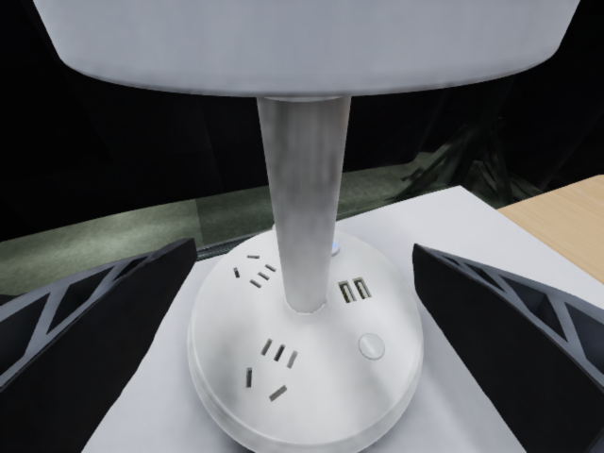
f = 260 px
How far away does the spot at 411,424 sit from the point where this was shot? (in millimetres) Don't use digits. one hundred twenty-two millimetres
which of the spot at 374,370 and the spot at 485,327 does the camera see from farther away the spot at 374,370
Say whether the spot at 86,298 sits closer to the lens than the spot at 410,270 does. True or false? true
